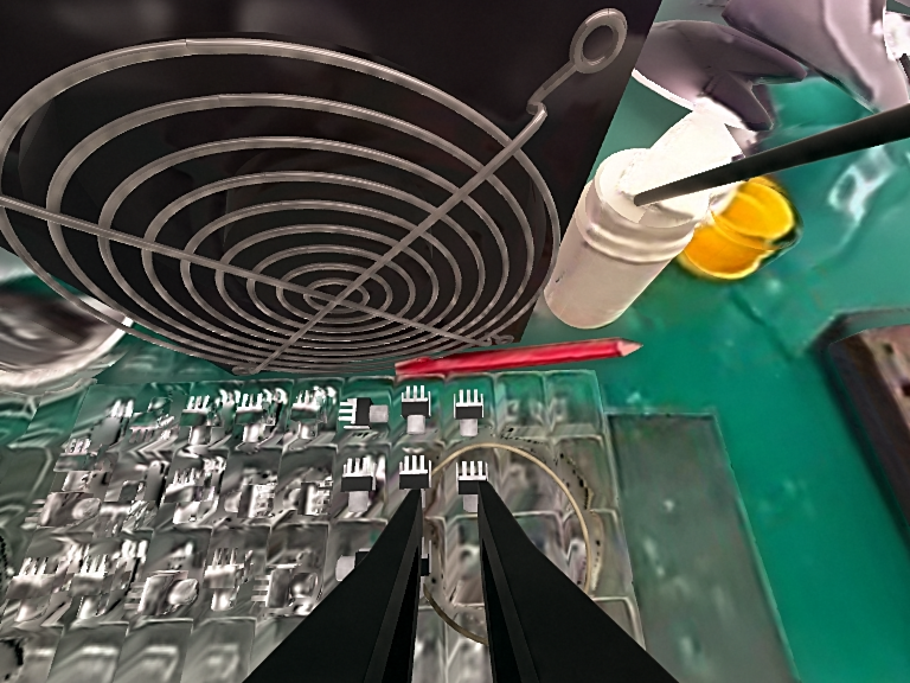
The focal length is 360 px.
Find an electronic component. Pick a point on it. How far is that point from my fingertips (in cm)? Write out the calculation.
Where the fingertips would meet: at (449, 502), depth: about 10.8 cm
Electronic component: at (74, 505), depth: about 11.7 cm
Ahead = object depth - fingertip depth = 11.7 - 10.8 = 0.9 cm
Right of the fingertips: about -12.2 cm
Down from the fingertips: about 0.5 cm
Straight-line distance = sqrt(ahead^2 + right^2 + down^2) = sqrt(0.9^2 + (-12.2)^2 + 0.5^2) = 12.2 cm
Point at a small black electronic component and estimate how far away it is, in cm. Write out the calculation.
Pixel: (415, 413)
Edges: (416, 386), (416, 435)
Size in pixels = 435 - 386 = 49 px
Real size: about 1.7 cm
Depth = focal length * real size / size in pixels = 360 * 1.7 / 49 = 12.5 cm
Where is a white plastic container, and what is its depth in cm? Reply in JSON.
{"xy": [634, 241], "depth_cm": 10.5}
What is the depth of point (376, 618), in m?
0.056
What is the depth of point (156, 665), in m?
0.107
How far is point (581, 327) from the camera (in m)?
0.153
